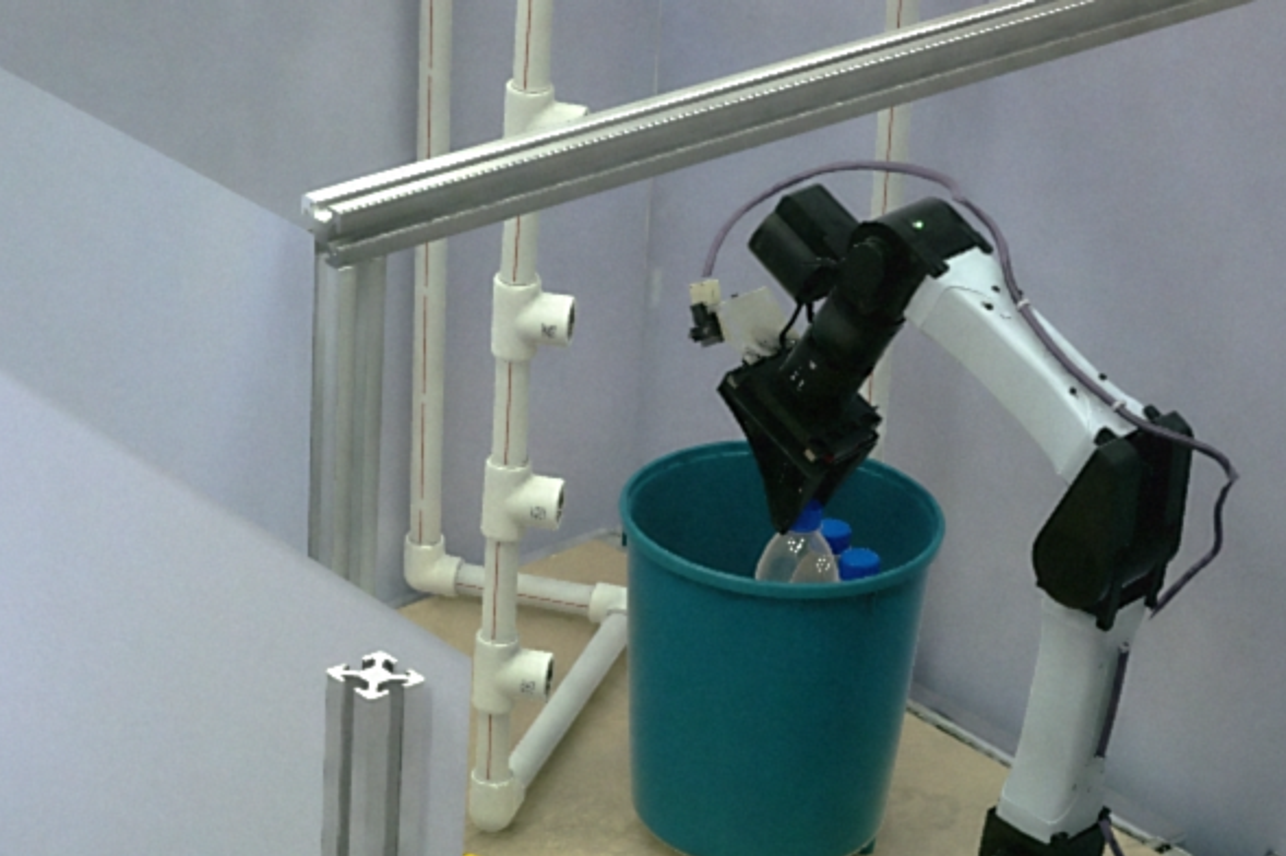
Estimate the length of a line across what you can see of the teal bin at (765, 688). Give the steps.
Physical size: about 21.9 cm
Opposite edges: (626, 664), (916, 652)
Size in pixels = sqrt((916 - 626)^2 + (664 - 652)^2) = 290 px
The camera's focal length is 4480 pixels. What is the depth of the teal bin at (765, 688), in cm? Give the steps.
Distance = focal length * physical size / size in pixels = 4480 * 21.9 / 290 = 338.3 cm
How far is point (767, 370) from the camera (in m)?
3.253
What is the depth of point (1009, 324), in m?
3.094
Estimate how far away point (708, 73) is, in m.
3.758
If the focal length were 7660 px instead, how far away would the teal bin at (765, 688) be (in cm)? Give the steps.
Distance = focal length * physical size / size in pixels = 7660 * 21.9 / 290 = 578.5 cm
